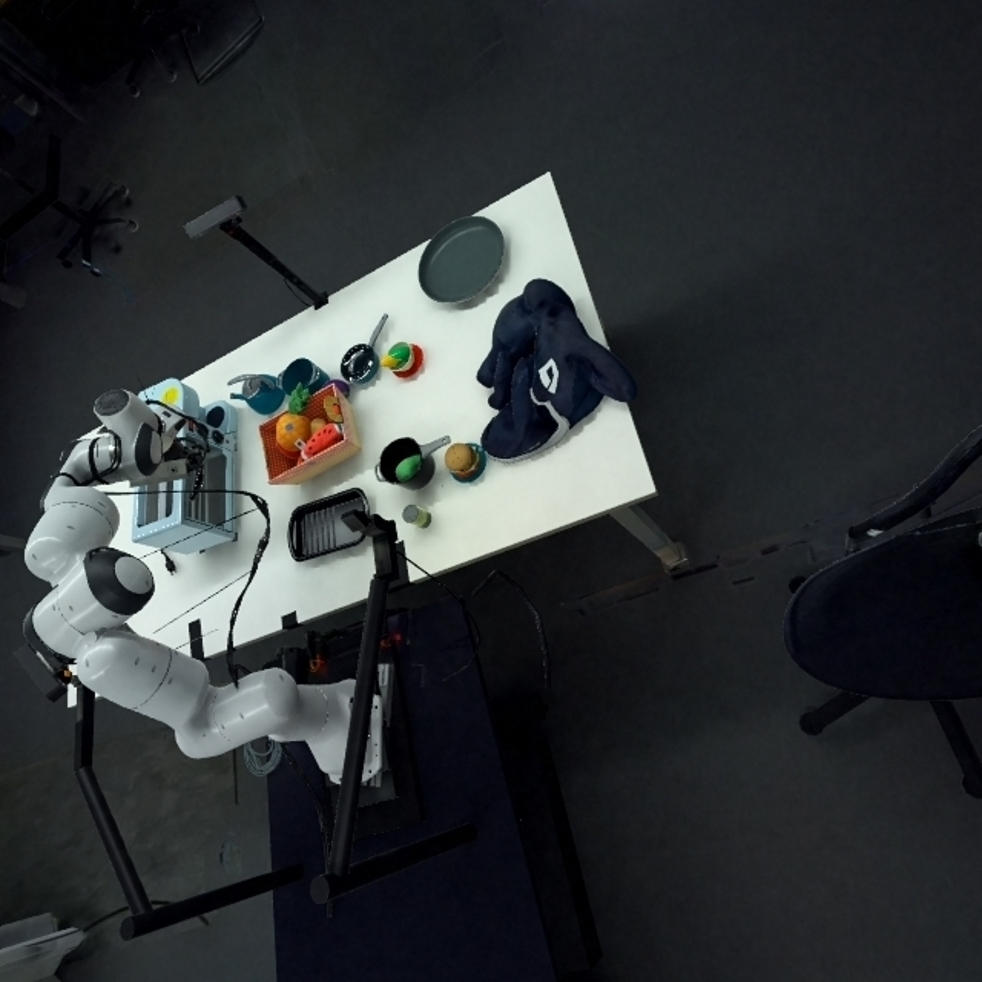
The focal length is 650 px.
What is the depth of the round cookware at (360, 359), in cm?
176.0
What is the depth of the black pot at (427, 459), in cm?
158.2
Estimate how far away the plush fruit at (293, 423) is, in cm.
171.6
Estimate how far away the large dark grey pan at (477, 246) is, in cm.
166.8
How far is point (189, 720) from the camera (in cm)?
111.1
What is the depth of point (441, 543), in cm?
152.6
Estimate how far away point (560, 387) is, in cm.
142.0
